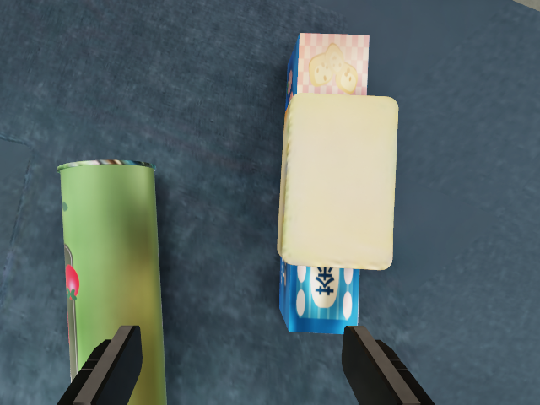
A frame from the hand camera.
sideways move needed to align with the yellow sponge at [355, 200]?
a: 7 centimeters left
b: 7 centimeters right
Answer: b
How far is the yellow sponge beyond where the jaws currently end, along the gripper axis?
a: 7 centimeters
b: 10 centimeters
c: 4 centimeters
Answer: a
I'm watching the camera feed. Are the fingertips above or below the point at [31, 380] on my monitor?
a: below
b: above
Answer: b
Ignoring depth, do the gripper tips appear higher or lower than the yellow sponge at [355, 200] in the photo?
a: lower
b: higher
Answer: a
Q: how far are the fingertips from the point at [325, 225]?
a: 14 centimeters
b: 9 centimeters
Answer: b
